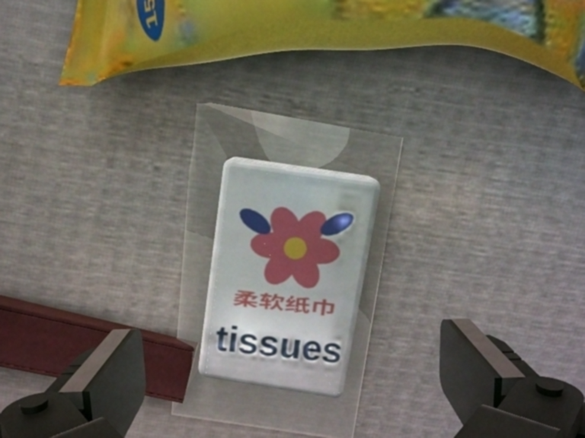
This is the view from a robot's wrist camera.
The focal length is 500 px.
How far is point (443,46) from the fingertips, broken down into sideways, up-down and forward-back?
Answer:
The gripper-frame move from the fingertips to point (443,46) is 7 centimeters to the right, 10 centimeters up and 10 centimeters forward.
Looking down the gripper's axis, how far ahead of the tips is the white packet located at (268,279)?
Answer:
Depth-wise, along the approach, the white packet located at (268,279) lies in front of the fingers by 8 centimeters.
would 2.7 centimeters of forward travel leave the gripper short of point (538,17)
Answer:
Yep.
Along the direction of approach, how far does point (411,282) lie ahead of the tips?
Answer:
In the gripper's forward direction, the gap from the tips to point (411,282) measures 10 centimeters.
Camera view: point (411,282) left or right of the gripper?
Answer:
Aligning the TCP with point (411,282) requires a shift to the right.
Side of point (538,17) with respect to the end effector: left or right?
Answer:
Compared with the jaws, point (538,17) is off to the right.
